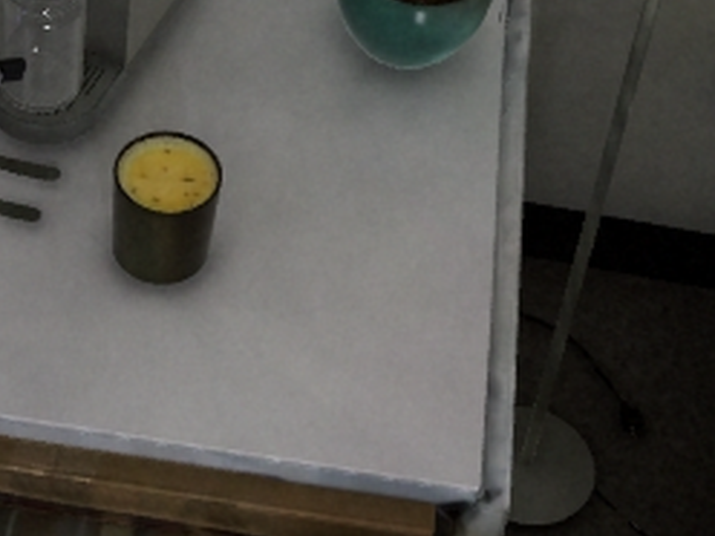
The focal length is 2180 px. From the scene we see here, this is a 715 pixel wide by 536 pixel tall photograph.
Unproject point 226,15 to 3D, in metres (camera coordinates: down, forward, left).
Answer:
(-0.234, 2.022, 0.121)

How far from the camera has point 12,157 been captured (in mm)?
1888

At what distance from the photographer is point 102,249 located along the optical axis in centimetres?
184.1

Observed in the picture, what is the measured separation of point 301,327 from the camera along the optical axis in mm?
1819

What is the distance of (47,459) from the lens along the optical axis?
175.1 cm

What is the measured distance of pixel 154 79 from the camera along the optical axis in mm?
1963

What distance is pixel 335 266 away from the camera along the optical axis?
1.862m

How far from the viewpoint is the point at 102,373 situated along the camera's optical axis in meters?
1.765

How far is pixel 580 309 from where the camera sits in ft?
8.960

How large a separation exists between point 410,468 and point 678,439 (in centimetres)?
94.5

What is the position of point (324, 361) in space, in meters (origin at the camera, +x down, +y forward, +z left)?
(0.077, 1.802, 0.027)

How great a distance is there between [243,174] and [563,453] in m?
0.800
